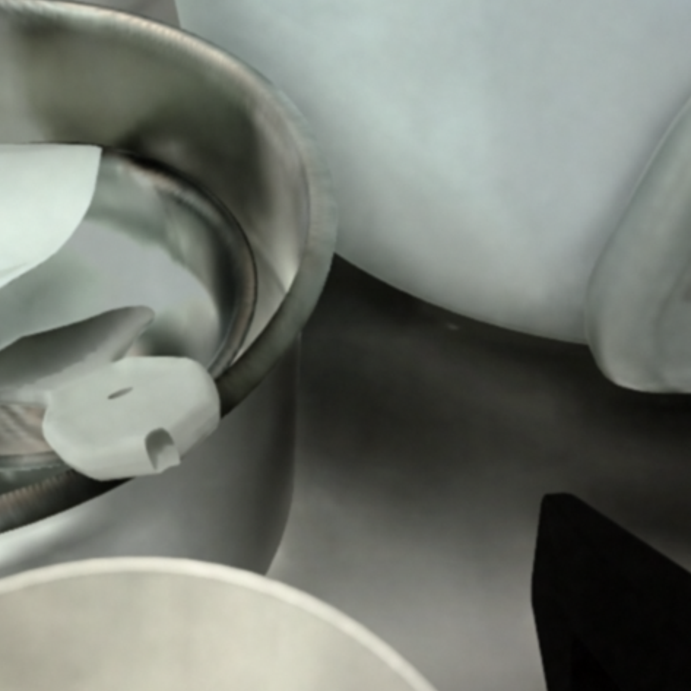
extra camera distance point (677, 178) compared to point (263, 678): 1.9 inches
point (56, 433) depth (from camera): 7.5 inches
camera depth of point (224, 189): 13.2 inches
distance point (224, 189) to point (398, 268): 2.5 inches
